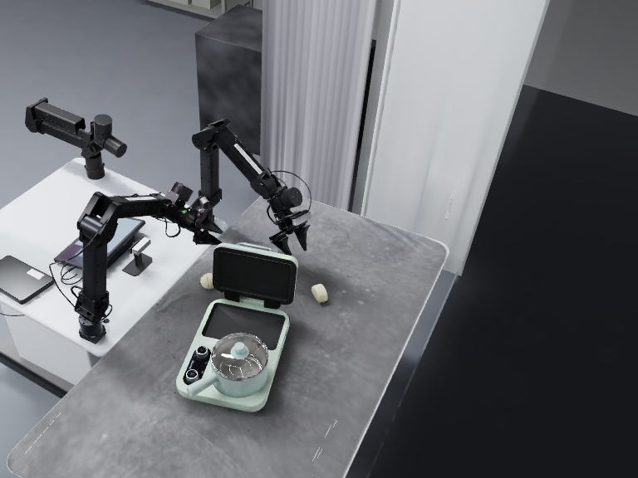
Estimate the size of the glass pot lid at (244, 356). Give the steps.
Physical size ≈ 15.5 cm
Edge pixels: (211, 356), (268, 356)
Size in pixels = 268 − 211 = 57 px
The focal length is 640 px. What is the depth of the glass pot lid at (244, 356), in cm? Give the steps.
Distance = focal length × physical size ÷ size in pixels = 640 × 15.5 ÷ 57 = 174.0 cm
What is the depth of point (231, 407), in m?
1.75
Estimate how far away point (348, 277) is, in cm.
220.4
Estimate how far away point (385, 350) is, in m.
1.98
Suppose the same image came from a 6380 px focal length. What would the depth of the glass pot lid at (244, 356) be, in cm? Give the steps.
Distance = focal length × physical size ÷ size in pixels = 6380 × 15.5 ÷ 57 = 1734.9 cm
